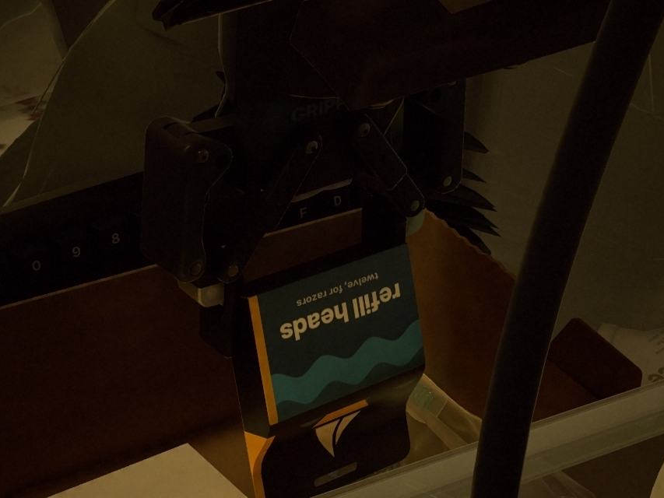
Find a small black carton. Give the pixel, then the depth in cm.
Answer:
[332,432], 78.8 cm

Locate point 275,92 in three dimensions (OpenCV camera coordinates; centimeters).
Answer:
(-2.1, -5.9, 70.4)

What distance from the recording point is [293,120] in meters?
0.716

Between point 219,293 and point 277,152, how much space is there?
0.062 metres

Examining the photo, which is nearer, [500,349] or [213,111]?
[500,349]

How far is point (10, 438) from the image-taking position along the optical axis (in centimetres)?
78.7

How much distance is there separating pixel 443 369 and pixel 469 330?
0.029 metres

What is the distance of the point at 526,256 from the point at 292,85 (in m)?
0.403

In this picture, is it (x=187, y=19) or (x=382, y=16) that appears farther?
(x=382, y=16)

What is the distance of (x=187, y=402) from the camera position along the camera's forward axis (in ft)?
2.751

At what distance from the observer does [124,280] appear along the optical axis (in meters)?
0.783

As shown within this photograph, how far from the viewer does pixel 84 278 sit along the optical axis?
0.809m

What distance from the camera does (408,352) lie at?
78.6 cm

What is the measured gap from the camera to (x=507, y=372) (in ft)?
1.002

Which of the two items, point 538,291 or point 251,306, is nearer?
point 538,291

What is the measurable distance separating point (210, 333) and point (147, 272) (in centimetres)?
5.2

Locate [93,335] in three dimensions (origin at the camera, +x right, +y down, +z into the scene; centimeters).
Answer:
(-10.1, 3.7, 78.8)

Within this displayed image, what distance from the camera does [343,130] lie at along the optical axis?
73.4cm
